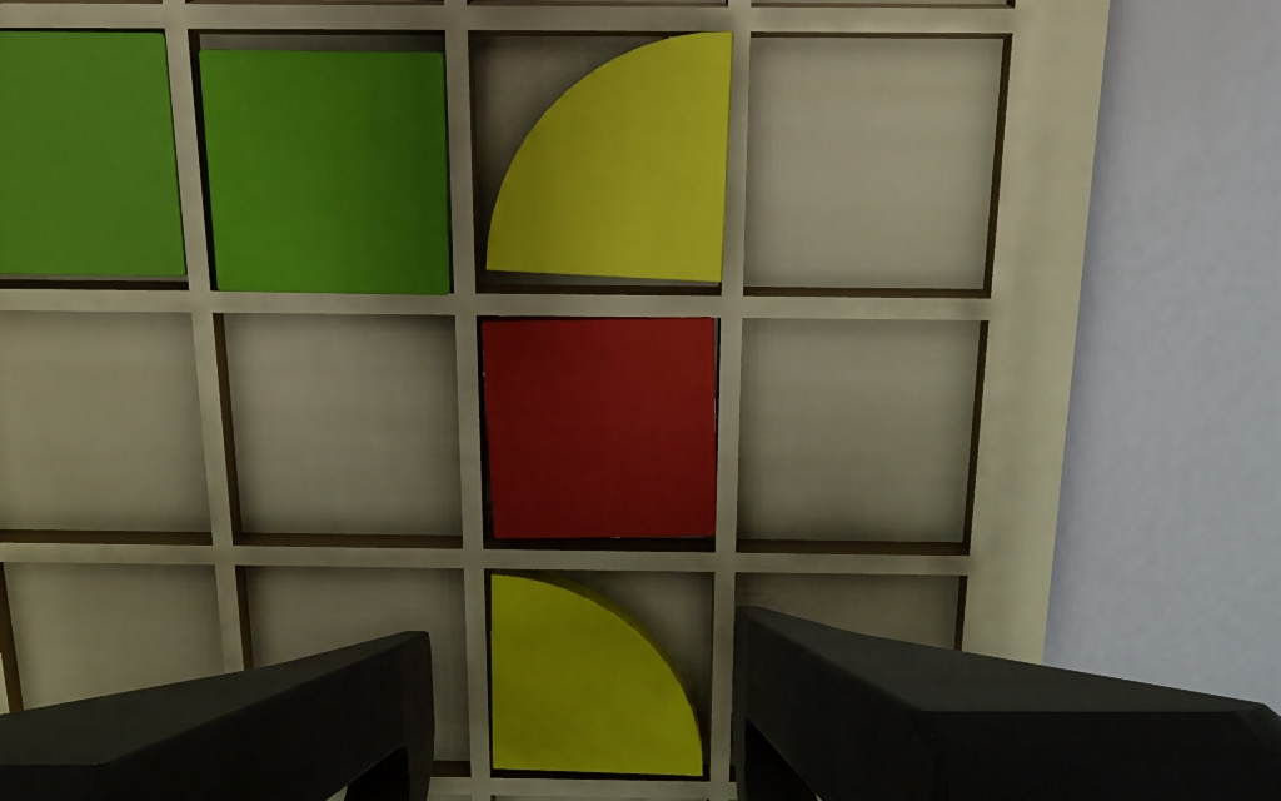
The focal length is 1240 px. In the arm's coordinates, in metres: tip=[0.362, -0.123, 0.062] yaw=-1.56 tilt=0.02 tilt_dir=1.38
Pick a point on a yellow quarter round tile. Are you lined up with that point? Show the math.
Yellow quarter round tile: at (569, 714)
Where the gripper would land: (586, 652)
Offset right in the image ≈ -0.002 m
Offset up in the image ≈ -0.008 m
Image right, in the arm's axes = (cos(yaw), sin(yaw)) = (cos(-1.56), sin(-1.56)) = (0.011, -1.000)
Image up, in the arm's axes = (-sin(yaw), cos(yaw)) = (1.000, 0.011)
Move = offset right × image right + offset up × image up = -0.002 × (0.011, -1.000) + (-0.008) × (1.000, 0.011) = (-0.008, 0.002) m
Target = tip + move = (0.362, -0.123) + (-0.008, 0.002) = (0.354, -0.121) m
Distance to move = √((-0.008)² + 0.002²) = 0.008 m
Lined up (within 0.02 m)? 0.008 < 0.02, so yes
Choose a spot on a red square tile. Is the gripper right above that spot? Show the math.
Red square tile: at (603, 449)
Where the gripper would land: (586, 652)
Offset right in the image ≈ 0.001 m
Offset up in the image ≈ 0.024 m
Image right, in the arm's axes = (cos(yaw), sin(yaw)) = (cos(-1.56), sin(-1.56)) = (0.011, -1.000)
Image up, in the arm's axes = (-sin(yaw), cos(yaw)) = (1.000, 0.011)
Move = offset right × image right + offset up × image up = 0.001 × (0.011, -1.000) + 0.024 × (1.000, 0.011) = (0.024, -0.001) m
Target = tip + move = (0.362, -0.123) + (0.024, -0.001) = (0.386, -0.124) m
Distance to move = √(0.024² + (-0.001)²) = 0.024 m
Lined up (within 0.02 m)? 0.024 ≥ 0.02, so no
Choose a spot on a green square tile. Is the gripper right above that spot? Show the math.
Green square tile: at (369, 149)
Where the gripper would land: (586, 652)
Offset right in the image ≈ -0.022 m
Offset up in the image ≈ 0.056 m
Image right, in the arm's axes = (cos(yaw), sin(yaw)) = (cos(-1.56), sin(-1.56)) = (0.011, -1.000)
Image up, in the arm's axes = (-sin(yaw), cos(yaw)) = (1.000, 0.011)
Move = offset right × image right + offset up × image up = -0.022 × (0.011, -1.000) + 0.056 × (1.000, 0.011) = (0.056, 0.023) m
Target = tip + move = (0.362, -0.123) + (0.056, 0.023) = (0.418, -0.100) m
Distance to move = √(0.056² + 0.023²) = 0.061 m
Lined up (within 0.02 m)? 0.061 ≥ 0.02, so no
